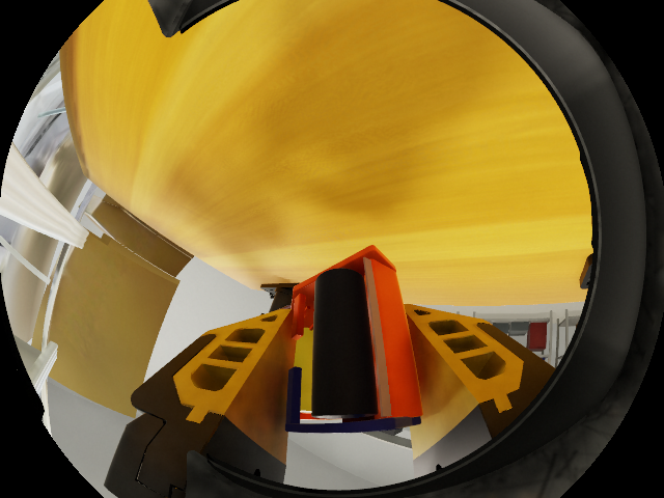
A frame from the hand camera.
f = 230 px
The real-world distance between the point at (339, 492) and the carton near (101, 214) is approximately 764 mm.
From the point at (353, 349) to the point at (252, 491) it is 54 mm.
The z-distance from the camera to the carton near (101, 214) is 412 mm.
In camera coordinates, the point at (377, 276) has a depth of 77 mm.
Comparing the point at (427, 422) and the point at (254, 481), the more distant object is the point at (427, 422).
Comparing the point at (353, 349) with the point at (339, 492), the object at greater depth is the point at (353, 349).
